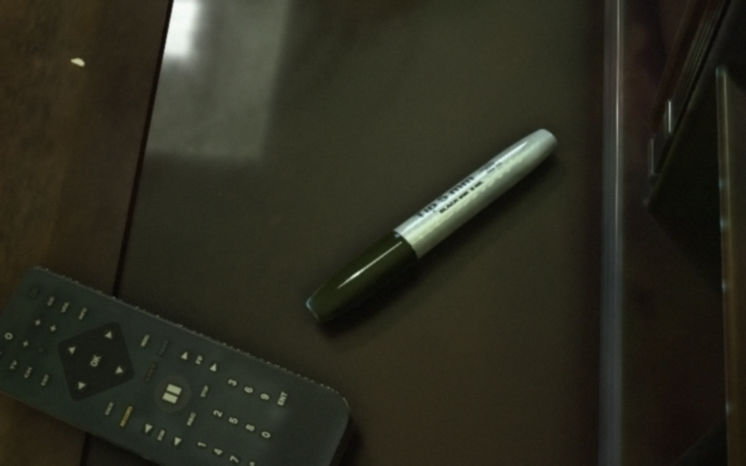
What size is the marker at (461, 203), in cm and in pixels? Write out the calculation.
Actual size ≈ 8.4 cm
Opposite edges: (408, 242), (554, 137)
Size in the image = √((554 - 408)² + (242 - 137)²) = 180 px
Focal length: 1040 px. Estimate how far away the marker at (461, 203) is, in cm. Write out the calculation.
Depth = focal length · actual size / size in the image = 1040 · 8.4 / 180 = 48.5 cm
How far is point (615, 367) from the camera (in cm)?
44.4
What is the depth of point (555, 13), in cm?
51.7
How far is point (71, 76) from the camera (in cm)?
53.3
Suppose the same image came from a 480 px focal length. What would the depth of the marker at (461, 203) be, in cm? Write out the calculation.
Depth = focal length · actual size / size in the image = 480 · 8.4 / 180 = 22.4 cm
